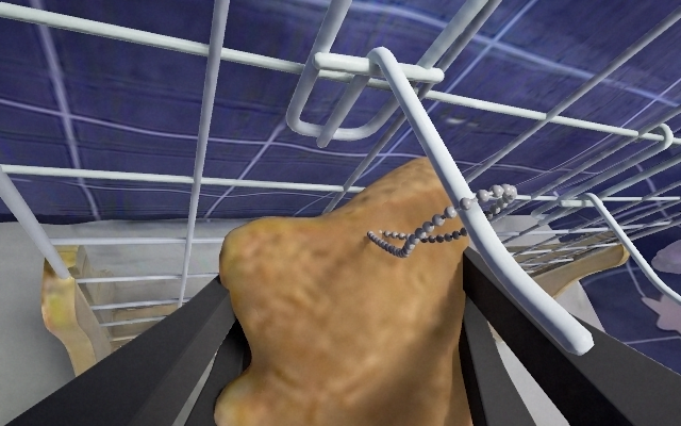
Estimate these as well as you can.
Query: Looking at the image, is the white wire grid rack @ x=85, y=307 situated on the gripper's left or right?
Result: left
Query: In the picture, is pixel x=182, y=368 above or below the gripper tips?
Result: below
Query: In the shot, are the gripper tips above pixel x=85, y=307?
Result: yes
